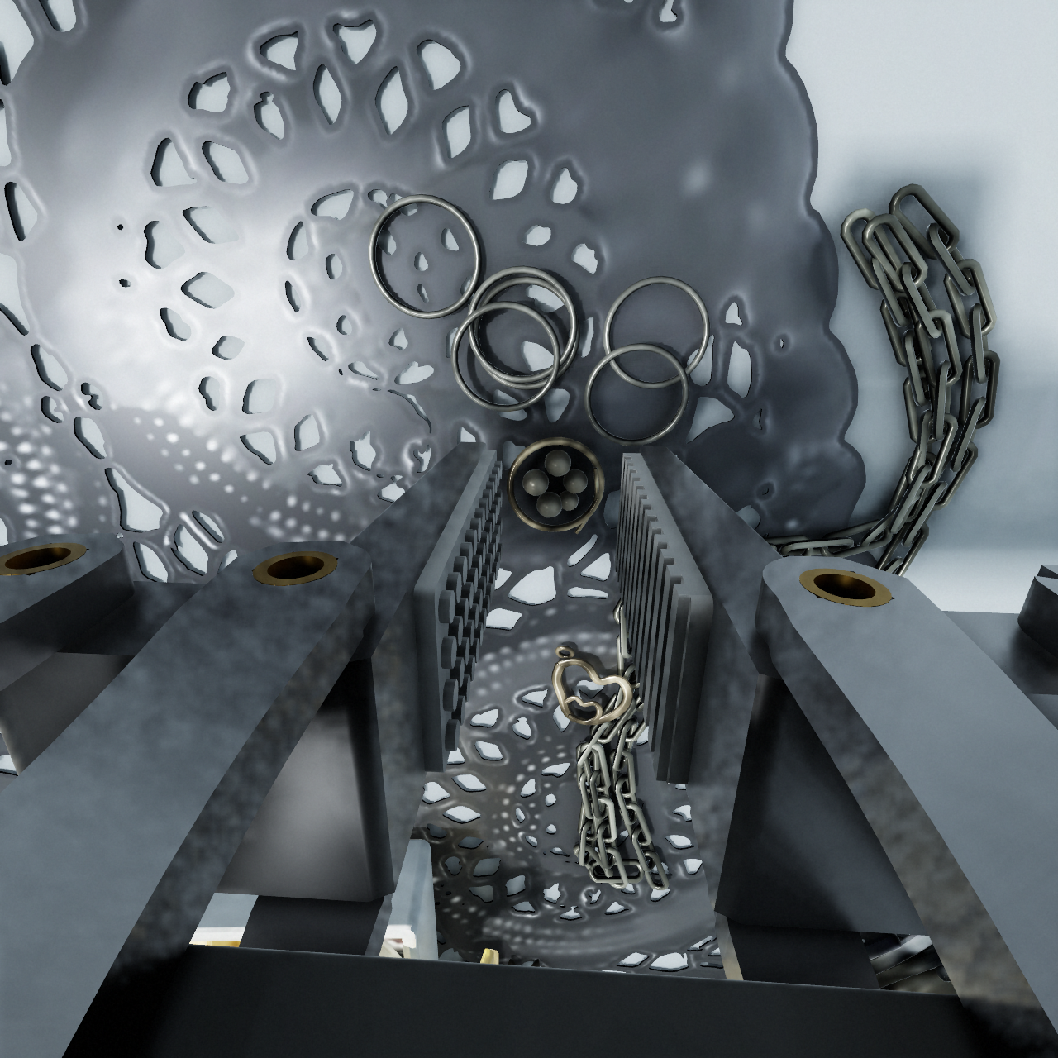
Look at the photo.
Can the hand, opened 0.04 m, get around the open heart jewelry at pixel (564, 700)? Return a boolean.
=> True
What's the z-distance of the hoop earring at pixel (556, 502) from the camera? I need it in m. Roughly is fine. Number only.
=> 0.12
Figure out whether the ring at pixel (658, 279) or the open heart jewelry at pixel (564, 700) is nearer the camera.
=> ring
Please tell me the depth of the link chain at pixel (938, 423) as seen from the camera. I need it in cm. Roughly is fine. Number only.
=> 12
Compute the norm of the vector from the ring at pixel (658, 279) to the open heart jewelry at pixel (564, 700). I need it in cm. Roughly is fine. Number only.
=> 10
